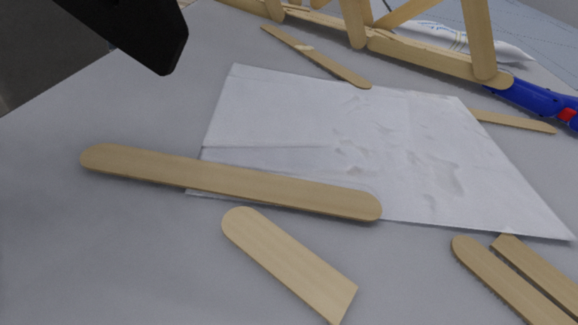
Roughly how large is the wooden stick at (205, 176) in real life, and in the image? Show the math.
True span ~ 15.4 cm
Endpoints: (82, 153), (382, 209)
Span in pixels = sqrt((382 - 82)**2 + (209 - 153)**2) = 305 px
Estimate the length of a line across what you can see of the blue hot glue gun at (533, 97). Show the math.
True span ~ 2.5 cm
Endpoints: (528, 110), (539, 86)
Span in pixels = sqrt((539 - 528)**2 + (110 - 86)**2) = 26 px
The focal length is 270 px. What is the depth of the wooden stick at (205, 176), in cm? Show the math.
Depth = focal length * true span / span in pixels = 270 * 15.4 / 305 = 13.6 cm
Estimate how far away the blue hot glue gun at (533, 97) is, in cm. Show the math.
Depth = focal length * true span / span in pixels = 270 * 2.5 / 26 = 26.0 cm
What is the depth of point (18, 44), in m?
0.345
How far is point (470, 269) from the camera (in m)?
0.127
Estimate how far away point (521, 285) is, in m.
0.125
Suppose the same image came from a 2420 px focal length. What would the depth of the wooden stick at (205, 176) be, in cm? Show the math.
Depth = focal length * true span / span in pixels = 2420 * 15.4 / 305 = 122.2 cm
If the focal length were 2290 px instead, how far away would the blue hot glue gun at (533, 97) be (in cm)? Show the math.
Depth = focal length * true span / span in pixels = 2290 * 2.5 / 26 = 220.2 cm
